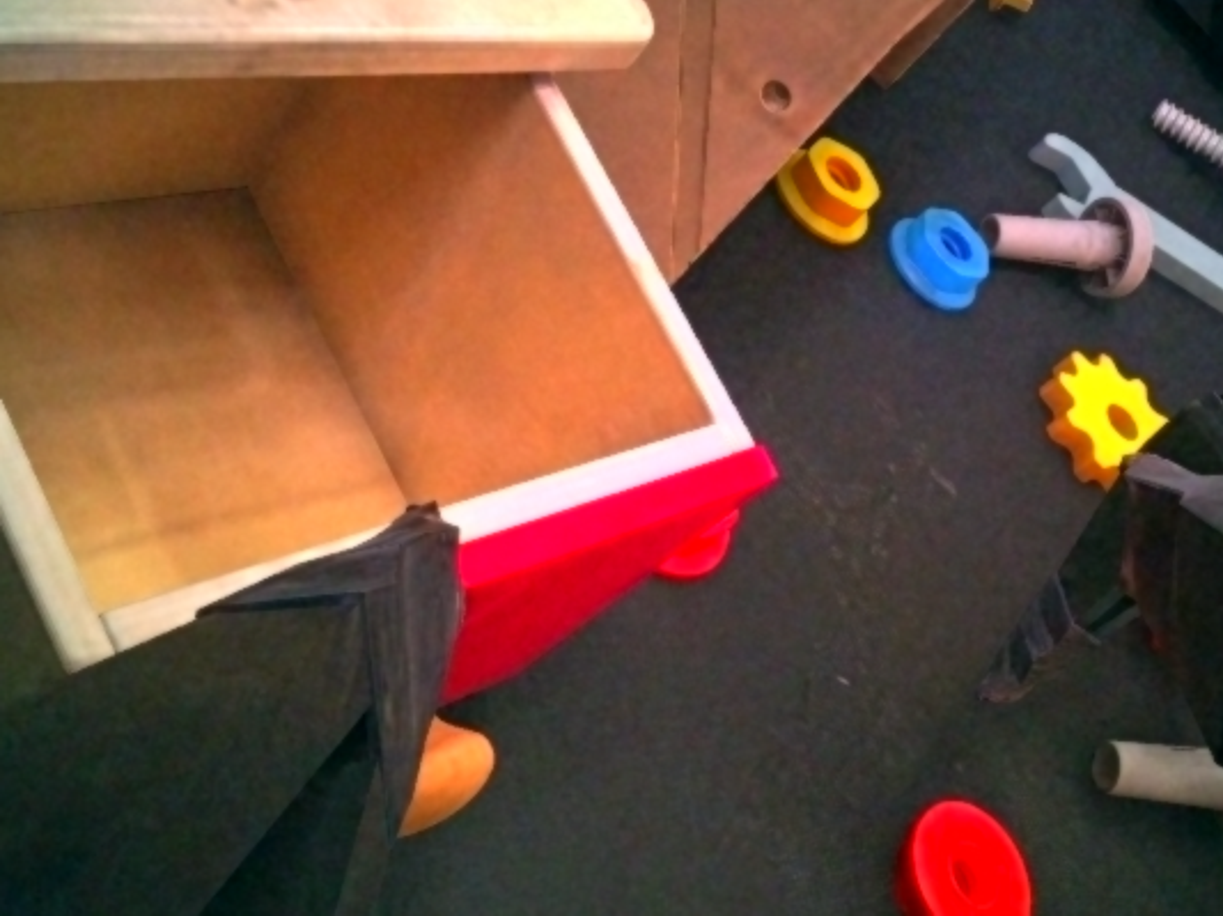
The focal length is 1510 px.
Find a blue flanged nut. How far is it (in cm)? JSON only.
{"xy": [960, 260], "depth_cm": 46.6}
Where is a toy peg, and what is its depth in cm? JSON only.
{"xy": [1109, 230], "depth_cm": 51.0}
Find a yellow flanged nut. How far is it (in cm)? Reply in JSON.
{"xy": [845, 180], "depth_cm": 46.1}
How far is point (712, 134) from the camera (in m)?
0.330
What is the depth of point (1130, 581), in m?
0.150
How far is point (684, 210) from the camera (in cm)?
34.6
